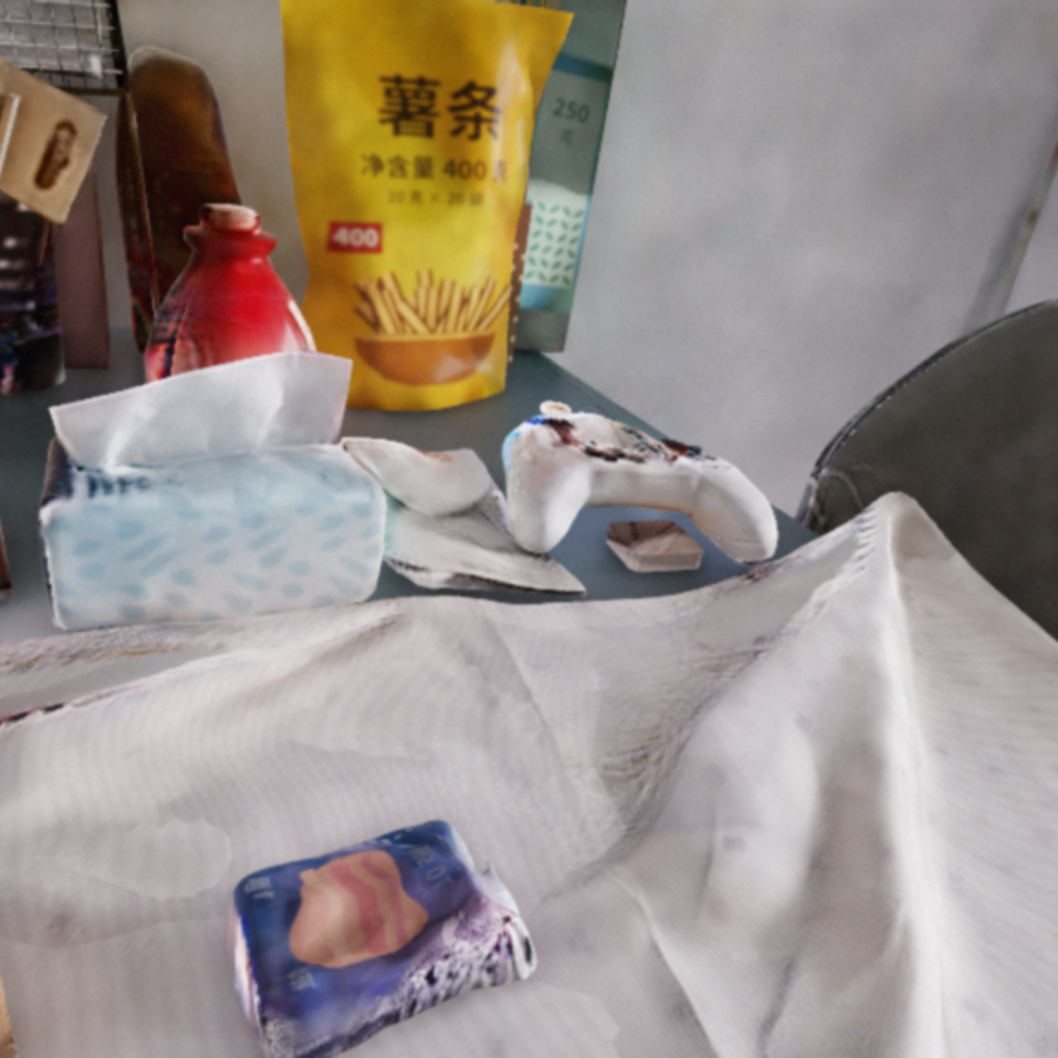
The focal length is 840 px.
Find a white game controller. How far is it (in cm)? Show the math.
Pixel: (568, 443)
Edges: (505, 474), (760, 492)
Span in pixels = sqrt((760 - 505)^2 + (492 - 474)^2) = 256 px
True span: about 14.6 cm
Distance from the camera = focal length * true span / span in pixels = 840 * 14.6 / 256 = 47.9 cm
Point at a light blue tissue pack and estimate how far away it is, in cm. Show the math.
Pixel: (155, 502)
Edges: (36, 524), (363, 470)
Span in pixels = sqrt((363 - 36)^2 + (524 - 470)^2) = 331 px
True span: about 13.3 cm
Distance from the camera = focal length * true span / span in pixels = 840 * 13.3 / 331 = 33.8 cm
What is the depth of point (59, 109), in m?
0.338
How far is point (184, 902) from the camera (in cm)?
24.1
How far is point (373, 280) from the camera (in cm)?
61.4
